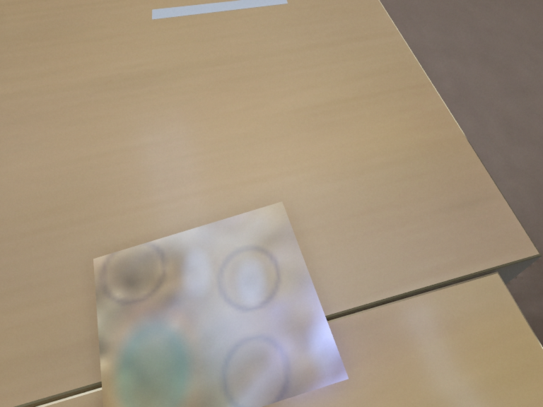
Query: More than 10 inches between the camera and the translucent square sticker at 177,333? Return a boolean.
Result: false
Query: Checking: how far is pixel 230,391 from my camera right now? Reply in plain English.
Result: The camera is separated from pixel 230,391 by 5.4 inches.
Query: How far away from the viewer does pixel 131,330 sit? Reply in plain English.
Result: The camera is separated from pixel 131,330 by 5.7 inches.
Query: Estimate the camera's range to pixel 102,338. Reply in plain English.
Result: Pixel 102,338 is at a depth of 5.6 inches.
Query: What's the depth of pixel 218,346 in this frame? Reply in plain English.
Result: Along the camera's viewing axis, pixel 218,346 is 5.7 inches out.
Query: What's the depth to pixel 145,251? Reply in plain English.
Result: From the viewpoint of this photo, pixel 145,251 is 6.3 inches away.
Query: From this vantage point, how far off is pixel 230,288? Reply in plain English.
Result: Along the camera's viewing axis, pixel 230,288 is 6.1 inches out.
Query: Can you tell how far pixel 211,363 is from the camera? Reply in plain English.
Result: In this image, the depth of pixel 211,363 is roughly 5.6 inches.
